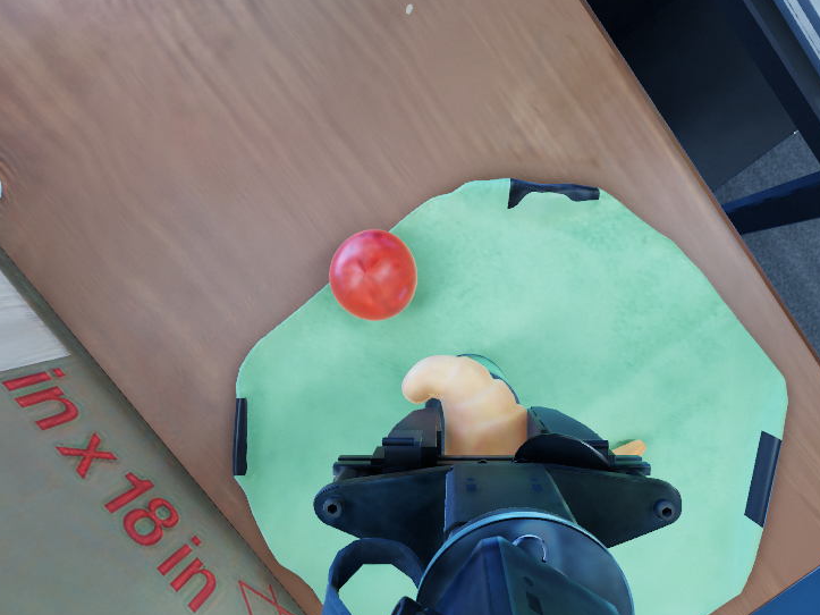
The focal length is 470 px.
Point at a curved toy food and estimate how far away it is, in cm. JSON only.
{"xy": [489, 423], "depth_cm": 17.8}
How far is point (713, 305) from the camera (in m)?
0.267
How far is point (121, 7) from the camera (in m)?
0.254
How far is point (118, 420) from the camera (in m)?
0.269
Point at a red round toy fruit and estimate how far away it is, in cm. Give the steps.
Location: (382, 278)
Opposite edges: (373, 229), (373, 320)
Span in pixels = 320 - 229 = 91 px
Real span ~ 4.5 cm
Depth = focal length * real span / span in pixels = 470 * 4.5 / 91 = 23.2 cm
